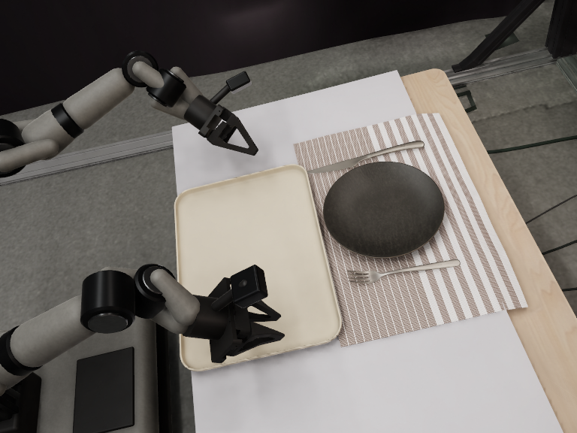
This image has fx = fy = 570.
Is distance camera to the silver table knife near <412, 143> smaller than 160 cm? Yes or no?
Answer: Yes
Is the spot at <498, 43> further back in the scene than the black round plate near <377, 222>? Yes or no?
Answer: Yes
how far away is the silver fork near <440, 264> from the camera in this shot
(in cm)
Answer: 93 cm
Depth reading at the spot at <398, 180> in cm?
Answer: 104 cm
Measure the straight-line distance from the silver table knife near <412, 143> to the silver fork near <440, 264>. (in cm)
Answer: 27 cm
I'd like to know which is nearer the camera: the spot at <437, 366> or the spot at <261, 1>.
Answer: The spot at <437, 366>
